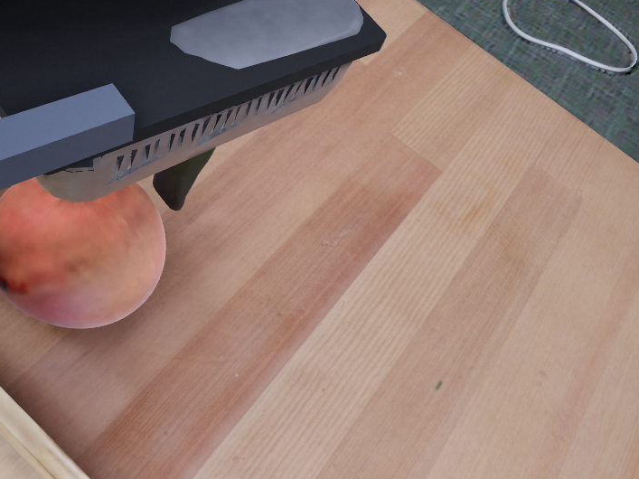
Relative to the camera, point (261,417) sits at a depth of 12.5 inches.
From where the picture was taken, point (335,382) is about 13.3 inches away.
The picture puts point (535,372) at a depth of 14.8 inches.
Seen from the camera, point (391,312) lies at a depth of 14.5 inches.
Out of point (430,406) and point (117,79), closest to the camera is point (117,79).
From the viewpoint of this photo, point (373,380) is 13.6 inches away.
